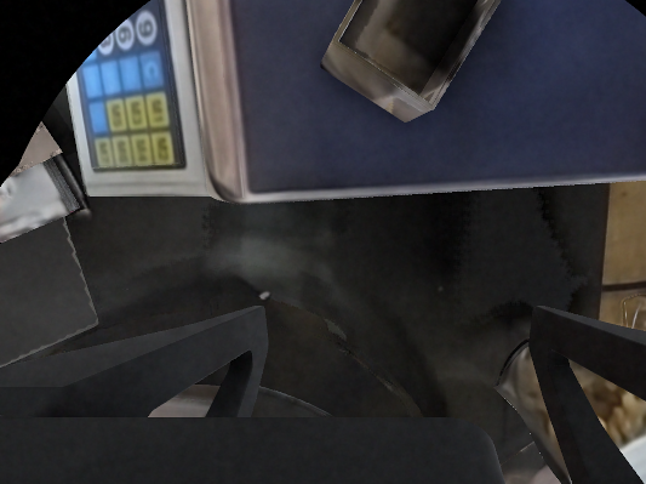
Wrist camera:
Q: How far should I advance the hand so its fingertips are level with the point at (578, 138)? Give it in inches. Round it. Number only.
A: 4
Q: The point at (486, 113) — how far ahead of the fingertips along the approach axis? Give it in inches. Round it. Number only.
A: 4
Q: Find the depth of the point at (400, 72). Give it in inches. Round it. Number only.
A: 7
Q: How far is the point at (578, 138) laterally from where the fingertips are? Give it in inches. Round it. Number only. Use signs: + is right.
A: +3
Q: Horizontal and vertical move so the jaws point at the point at (400, 72)? Give it in inches. Round it. Number only. Count right and up as positive.
A: [+0, +3]
